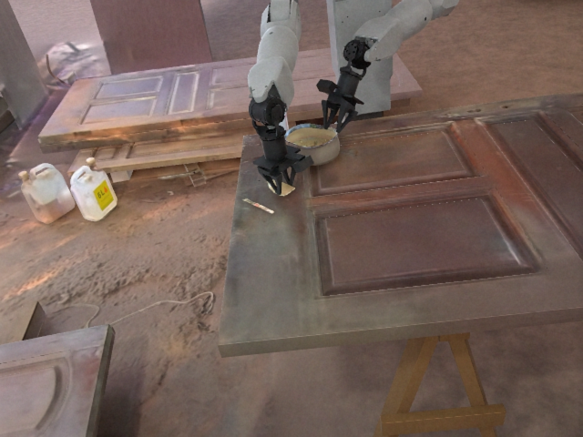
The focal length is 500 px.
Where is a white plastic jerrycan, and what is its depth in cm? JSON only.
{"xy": [95, 207], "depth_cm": 255.7}
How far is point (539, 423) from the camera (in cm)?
147.4
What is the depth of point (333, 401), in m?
1.630
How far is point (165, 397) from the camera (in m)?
1.743
